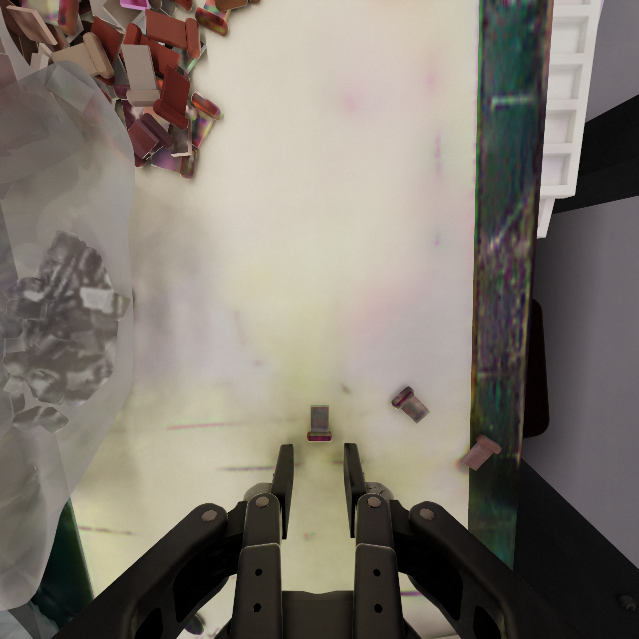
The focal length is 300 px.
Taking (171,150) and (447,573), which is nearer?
(447,573)

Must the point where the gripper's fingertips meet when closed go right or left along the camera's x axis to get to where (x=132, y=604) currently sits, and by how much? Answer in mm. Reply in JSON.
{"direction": "left", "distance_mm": 49}

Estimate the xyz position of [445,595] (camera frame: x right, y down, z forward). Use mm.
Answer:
(43, 94, 102)

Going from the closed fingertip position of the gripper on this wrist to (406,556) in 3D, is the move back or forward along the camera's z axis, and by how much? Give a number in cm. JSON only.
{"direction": "back", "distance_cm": 5.4}

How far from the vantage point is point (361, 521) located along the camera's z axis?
0.10 metres

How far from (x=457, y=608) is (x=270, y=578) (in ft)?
0.21

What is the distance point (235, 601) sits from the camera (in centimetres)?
7.7

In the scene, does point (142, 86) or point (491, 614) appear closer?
point (491, 614)

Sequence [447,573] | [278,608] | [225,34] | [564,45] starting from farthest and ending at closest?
[564,45] > [225,34] > [447,573] > [278,608]

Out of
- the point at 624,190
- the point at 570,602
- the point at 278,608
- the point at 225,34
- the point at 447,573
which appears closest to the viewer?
the point at 278,608

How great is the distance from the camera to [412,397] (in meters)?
0.16

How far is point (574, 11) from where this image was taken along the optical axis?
470 millimetres

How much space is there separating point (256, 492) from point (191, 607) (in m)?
0.04

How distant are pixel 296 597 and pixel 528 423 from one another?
0.67 metres

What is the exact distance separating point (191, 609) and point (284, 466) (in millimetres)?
55

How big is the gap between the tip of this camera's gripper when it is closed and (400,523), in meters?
0.06

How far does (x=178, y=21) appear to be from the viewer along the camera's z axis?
0.406ft

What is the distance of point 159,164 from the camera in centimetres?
13.9

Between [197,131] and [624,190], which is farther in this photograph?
[624,190]

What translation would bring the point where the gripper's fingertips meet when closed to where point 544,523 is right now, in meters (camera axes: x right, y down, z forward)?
(0.379, 0.269, 0.343)

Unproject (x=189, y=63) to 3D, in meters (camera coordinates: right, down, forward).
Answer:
(-0.057, -0.113, 0.131)

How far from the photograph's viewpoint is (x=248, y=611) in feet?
0.24

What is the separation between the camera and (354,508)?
0.398ft

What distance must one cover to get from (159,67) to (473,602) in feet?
0.72

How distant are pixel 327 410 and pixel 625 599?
546mm

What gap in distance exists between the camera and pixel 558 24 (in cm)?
48.5

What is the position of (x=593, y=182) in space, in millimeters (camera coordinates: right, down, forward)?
(586, -293, 638)
